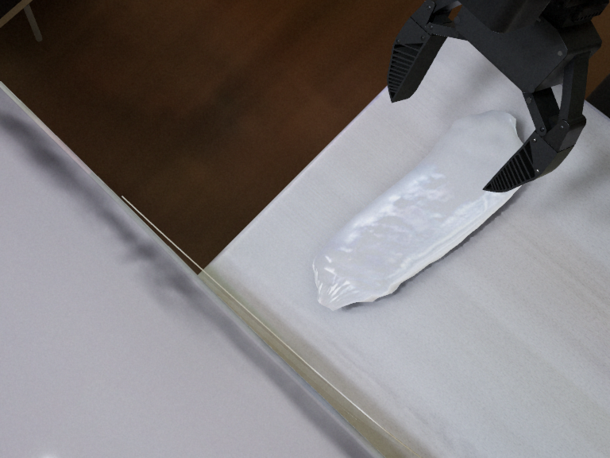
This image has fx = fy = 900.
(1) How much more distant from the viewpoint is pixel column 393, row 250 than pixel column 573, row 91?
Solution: 6.4 inches
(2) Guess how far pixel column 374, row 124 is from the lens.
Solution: 32.9 inches
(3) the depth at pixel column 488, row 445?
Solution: 29.1 inches
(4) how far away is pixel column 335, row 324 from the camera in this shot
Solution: 30.9 inches
